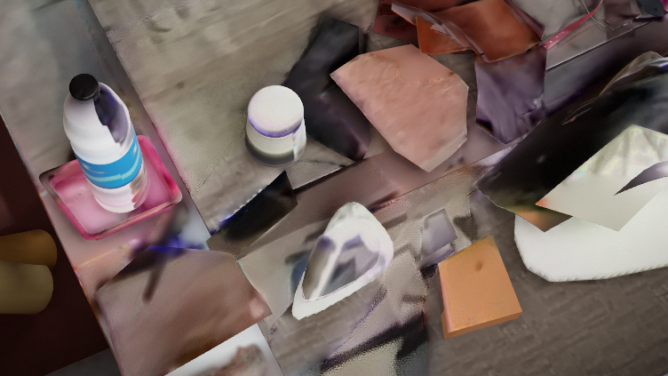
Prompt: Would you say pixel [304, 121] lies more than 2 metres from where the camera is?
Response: no

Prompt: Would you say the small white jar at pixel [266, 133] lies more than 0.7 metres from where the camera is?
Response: yes

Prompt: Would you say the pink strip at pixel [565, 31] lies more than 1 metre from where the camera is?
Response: yes

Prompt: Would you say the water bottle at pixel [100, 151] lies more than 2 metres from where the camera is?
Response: no

